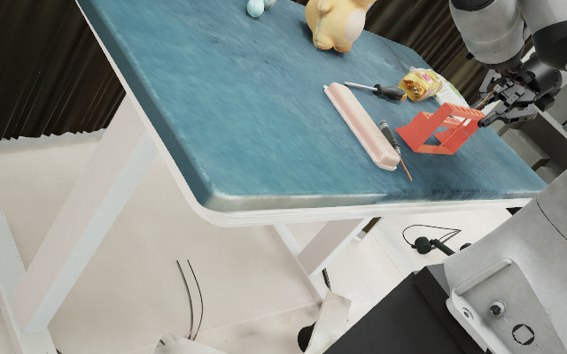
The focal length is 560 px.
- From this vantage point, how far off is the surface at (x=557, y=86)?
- 43.5 in
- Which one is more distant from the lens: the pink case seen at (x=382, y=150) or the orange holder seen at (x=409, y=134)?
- The orange holder
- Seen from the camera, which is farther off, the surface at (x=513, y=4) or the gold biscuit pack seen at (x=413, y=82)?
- The gold biscuit pack seen at (x=413, y=82)
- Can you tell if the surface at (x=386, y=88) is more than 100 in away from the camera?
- No
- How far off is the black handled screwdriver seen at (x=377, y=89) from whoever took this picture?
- 44.4 in
